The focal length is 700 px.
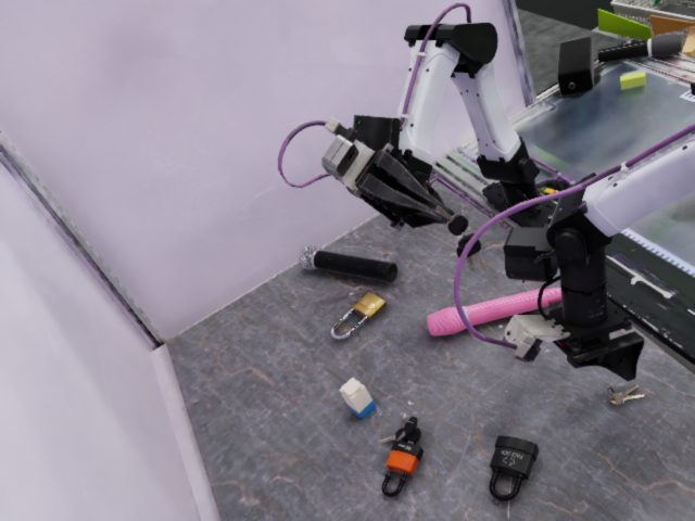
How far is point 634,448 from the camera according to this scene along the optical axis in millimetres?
938

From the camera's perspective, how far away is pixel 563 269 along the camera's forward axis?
2.904 feet

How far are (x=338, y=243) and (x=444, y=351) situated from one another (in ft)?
1.414

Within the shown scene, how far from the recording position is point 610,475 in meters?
0.922

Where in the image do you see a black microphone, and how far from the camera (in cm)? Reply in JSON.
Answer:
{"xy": [378, 270], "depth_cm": 135.3}

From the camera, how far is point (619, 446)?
3.109ft

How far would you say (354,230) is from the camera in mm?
1540

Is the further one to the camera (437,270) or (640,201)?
(437,270)

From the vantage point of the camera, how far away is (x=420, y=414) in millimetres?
1108

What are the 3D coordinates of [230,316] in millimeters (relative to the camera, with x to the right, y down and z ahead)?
(-246, 118, 1474)

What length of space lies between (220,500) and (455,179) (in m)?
0.829

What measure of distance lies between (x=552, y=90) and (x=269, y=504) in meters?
1.157

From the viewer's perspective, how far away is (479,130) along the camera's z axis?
1222 mm

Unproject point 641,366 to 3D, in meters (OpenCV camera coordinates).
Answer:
(0.431, 0.155, 1.027)

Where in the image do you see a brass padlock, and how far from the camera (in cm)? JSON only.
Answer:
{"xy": [374, 305], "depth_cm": 131.2}

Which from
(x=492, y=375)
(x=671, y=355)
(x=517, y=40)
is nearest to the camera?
(x=671, y=355)

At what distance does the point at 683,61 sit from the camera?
155.6 centimetres

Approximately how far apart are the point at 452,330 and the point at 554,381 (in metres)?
0.195

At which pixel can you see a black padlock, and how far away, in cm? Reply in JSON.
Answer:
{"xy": [508, 449], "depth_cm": 97.3}

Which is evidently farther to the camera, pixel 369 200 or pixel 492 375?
pixel 492 375
